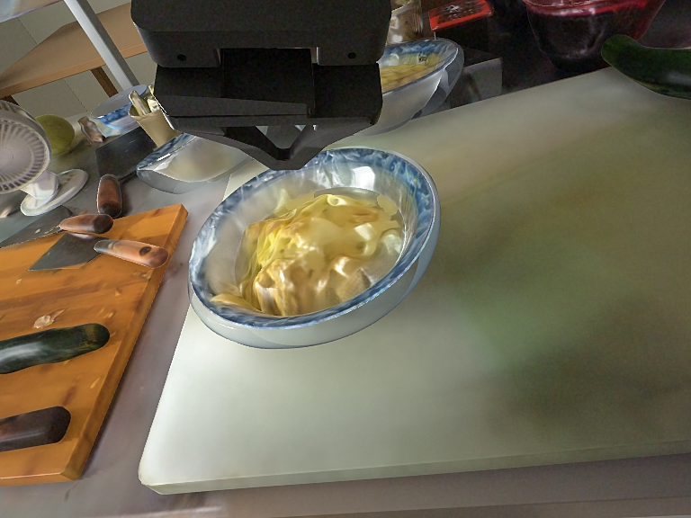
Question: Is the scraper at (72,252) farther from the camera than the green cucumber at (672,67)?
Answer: Yes.

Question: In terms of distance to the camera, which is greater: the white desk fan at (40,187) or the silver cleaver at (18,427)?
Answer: The white desk fan.

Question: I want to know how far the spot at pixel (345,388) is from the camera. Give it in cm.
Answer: Depth: 33.3 cm.

